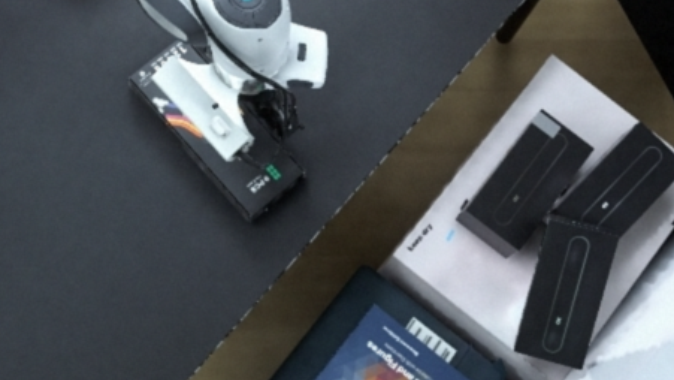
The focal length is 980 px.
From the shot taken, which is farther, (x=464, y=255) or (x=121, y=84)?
(x=464, y=255)

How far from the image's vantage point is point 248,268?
1.263 metres

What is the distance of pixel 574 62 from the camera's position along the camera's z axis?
2.182m

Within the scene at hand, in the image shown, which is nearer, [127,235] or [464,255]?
[127,235]

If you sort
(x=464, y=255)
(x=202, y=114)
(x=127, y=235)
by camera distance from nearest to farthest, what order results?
1. (x=202, y=114)
2. (x=127, y=235)
3. (x=464, y=255)

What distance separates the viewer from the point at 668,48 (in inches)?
83.32

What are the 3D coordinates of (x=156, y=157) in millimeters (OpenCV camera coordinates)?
(-238, -42, 1286)

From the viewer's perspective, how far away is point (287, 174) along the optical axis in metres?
1.261

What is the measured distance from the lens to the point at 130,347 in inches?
48.33

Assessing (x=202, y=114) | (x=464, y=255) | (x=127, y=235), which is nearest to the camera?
(x=202, y=114)

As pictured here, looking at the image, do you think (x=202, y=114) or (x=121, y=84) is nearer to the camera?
(x=202, y=114)

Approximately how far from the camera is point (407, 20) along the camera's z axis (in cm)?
136.0

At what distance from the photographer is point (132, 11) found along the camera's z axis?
4.360ft

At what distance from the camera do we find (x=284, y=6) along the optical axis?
3.228ft

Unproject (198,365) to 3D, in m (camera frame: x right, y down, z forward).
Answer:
(-0.176, 0.223, 1.230)

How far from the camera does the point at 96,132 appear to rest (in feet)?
4.222

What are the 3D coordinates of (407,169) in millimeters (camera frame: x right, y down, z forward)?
(150, -43, 2093)

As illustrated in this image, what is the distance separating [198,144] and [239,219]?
0.111 meters

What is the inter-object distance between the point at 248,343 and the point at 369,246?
32.3cm

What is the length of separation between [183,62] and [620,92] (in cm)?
132.4

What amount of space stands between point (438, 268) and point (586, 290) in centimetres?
23.1

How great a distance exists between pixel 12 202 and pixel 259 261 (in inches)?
12.81

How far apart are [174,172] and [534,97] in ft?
2.021
